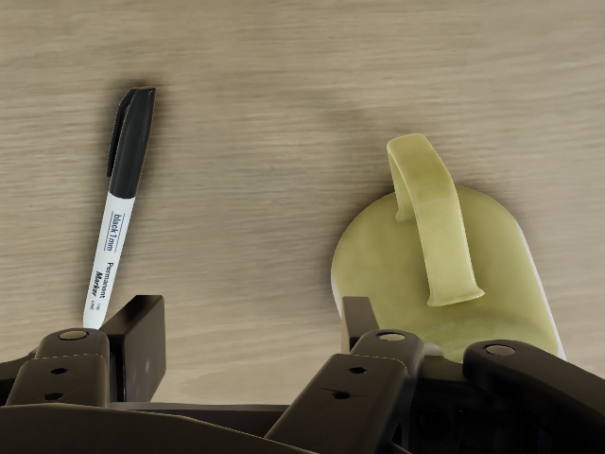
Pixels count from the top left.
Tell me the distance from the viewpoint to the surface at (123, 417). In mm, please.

It's 28 millimetres away.

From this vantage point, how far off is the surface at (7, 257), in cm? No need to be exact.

It's 31 centimetres away.

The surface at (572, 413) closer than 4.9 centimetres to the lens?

no

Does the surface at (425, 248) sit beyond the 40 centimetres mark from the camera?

no

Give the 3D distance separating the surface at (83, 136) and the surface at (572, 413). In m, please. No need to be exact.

Approximately 0.25 metres.

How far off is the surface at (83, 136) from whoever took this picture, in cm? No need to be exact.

Close to 28 centimetres.

